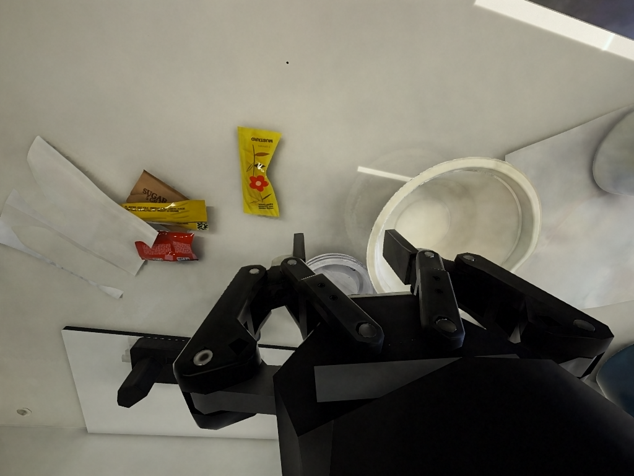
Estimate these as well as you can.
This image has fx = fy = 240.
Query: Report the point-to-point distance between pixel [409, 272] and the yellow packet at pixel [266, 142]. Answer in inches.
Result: 6.2 inches
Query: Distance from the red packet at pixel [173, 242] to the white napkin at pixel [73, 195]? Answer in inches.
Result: 3.6 inches
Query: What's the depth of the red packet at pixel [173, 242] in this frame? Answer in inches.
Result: 9.1 inches
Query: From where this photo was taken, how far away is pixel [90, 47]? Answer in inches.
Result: 7.0 inches
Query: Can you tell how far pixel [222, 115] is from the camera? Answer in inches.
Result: 8.0 inches
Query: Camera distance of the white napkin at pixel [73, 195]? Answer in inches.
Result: 8.4 inches
